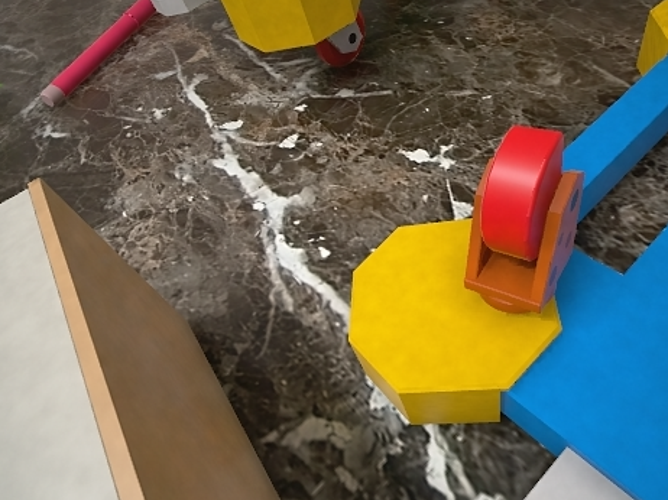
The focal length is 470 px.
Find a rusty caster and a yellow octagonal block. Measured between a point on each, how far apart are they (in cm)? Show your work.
Rusty caster: pixel (522, 210), depth ≈ 9.3 cm
Yellow octagonal block: pixel (435, 367), depth ≈ 11.2 cm
Difference in the image plane ≈ 3.7 cm
Depth difference = 11.2 - 9.3 = 1.9 cm
Distance = sqrt(difference in the image plane^2 + depth difference^2) = sqrt(3.7^2 + 1.9^2) = 4.2 cm
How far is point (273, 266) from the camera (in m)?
0.174
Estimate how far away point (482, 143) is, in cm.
18.9
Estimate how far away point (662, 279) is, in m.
0.116
